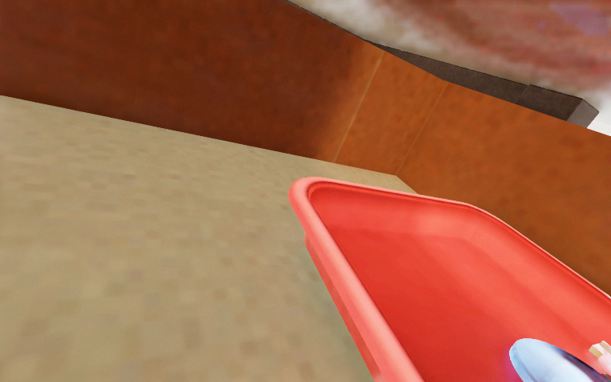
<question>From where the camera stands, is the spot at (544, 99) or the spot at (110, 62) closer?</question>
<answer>spot at (110, 62)</answer>
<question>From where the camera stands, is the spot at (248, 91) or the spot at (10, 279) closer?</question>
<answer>spot at (10, 279)</answer>
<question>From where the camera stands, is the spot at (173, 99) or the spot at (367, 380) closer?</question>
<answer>spot at (367, 380)</answer>
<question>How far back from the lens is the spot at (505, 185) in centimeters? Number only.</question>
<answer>26.0</answer>
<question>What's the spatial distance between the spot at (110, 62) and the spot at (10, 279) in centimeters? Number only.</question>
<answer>16.6</answer>
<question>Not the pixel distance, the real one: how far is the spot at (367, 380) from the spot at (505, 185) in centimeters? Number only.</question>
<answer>23.0</answer>
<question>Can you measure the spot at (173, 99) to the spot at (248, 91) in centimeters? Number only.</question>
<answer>6.1</answer>
